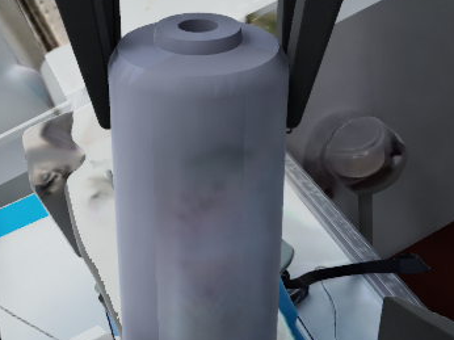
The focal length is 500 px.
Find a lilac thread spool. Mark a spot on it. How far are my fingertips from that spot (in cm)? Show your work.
Where the fingertips would meet: at (189, 319), depth ≈ 11.7 cm
Lilac thread spool: at (176, 118), depth ≈ 10.0 cm
Forward = object depth - fingertip depth = 10.0 - 11.7 = -1.7 cm
Right of the fingertips ≈ -0.2 cm
Down from the fingertips ≈ -4.6 cm
Total distance = √(forward² + right² + down²) = √((-1.7)² + (-0.2)² + (-4.6)²) = 4.9 cm
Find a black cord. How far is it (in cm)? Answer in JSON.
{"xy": [395, 265], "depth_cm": 49.6}
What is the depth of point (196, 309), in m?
0.127
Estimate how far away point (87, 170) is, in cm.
40.7
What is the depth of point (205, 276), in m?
0.121
